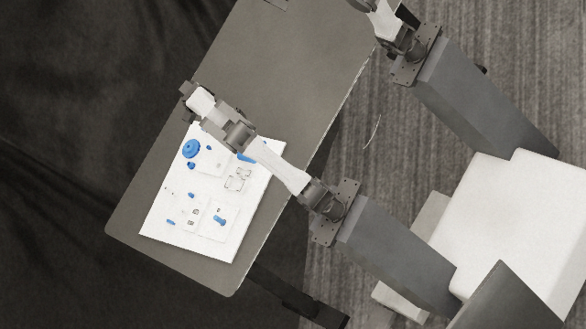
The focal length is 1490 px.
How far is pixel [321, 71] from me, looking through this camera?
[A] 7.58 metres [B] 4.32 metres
B
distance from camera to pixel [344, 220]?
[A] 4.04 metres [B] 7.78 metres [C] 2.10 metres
A
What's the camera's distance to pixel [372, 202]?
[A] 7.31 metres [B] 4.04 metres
B
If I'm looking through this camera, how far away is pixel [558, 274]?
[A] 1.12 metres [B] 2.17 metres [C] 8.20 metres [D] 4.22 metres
D
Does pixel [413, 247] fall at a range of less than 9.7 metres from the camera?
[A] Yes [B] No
A
